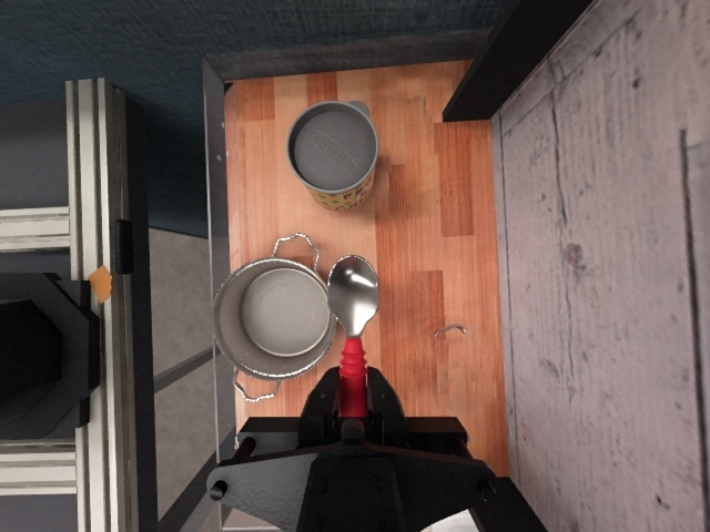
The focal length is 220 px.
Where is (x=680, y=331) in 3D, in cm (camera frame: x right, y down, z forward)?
(13.9, 2.8, 9.5)

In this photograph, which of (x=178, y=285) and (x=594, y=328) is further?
(x=178, y=285)

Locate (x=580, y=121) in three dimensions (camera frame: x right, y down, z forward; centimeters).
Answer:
(13.5, -8.7, 13.2)

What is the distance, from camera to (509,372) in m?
0.207

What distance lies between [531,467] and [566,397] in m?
0.086

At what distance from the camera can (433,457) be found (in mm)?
79

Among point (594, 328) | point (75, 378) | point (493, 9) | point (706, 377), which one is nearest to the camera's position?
point (706, 377)

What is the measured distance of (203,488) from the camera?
1.144 ft

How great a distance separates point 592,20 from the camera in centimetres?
12.3

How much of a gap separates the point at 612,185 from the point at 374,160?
5.32 inches

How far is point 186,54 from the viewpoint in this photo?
201 millimetres

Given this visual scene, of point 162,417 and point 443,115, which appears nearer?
point 443,115

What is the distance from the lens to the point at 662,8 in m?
0.096

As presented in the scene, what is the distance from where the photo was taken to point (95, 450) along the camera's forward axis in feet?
0.700

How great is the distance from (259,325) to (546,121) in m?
0.290

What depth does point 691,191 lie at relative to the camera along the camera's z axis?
0.090 m

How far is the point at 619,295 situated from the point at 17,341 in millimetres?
420
